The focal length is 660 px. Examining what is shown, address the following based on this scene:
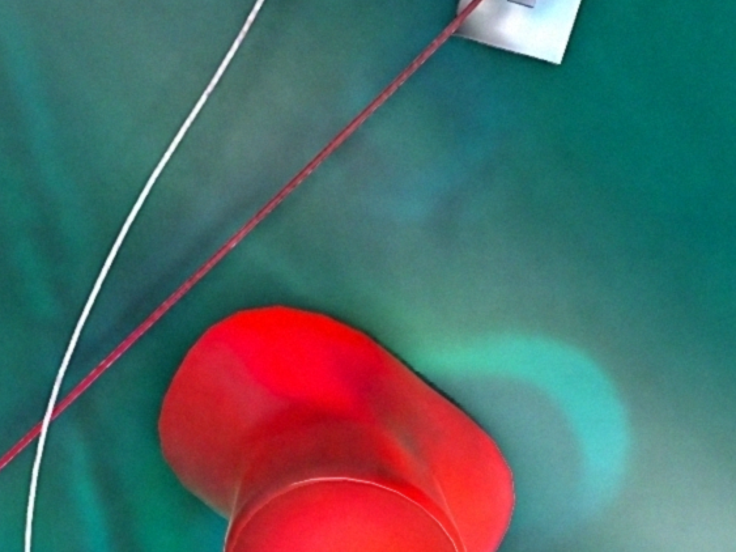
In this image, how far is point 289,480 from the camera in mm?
108

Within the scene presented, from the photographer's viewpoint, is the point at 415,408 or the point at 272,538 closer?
the point at 272,538

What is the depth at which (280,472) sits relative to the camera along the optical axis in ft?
0.36

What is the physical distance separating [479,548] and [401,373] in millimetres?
44

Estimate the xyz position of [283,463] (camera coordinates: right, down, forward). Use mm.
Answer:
(-15, 32, 112)

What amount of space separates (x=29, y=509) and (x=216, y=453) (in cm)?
3.8

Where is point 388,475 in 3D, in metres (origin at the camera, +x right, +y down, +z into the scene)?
(0.003, 0.032, 0.109)

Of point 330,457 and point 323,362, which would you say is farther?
point 323,362

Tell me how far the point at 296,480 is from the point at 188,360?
0.153 feet

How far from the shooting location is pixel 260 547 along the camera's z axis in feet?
0.36

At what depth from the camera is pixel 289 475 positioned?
0.356ft

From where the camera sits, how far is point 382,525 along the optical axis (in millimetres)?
109

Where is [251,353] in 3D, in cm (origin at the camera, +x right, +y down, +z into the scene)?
(-2.4, 1.6, 13.5)

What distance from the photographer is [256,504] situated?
108mm

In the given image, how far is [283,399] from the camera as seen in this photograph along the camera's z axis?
12.8 centimetres

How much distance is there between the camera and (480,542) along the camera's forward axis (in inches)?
5.87

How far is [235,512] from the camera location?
0.11 m

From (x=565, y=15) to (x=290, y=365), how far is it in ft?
0.28

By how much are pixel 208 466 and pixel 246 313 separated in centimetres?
3.2

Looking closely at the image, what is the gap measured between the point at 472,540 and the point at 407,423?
3.5 centimetres
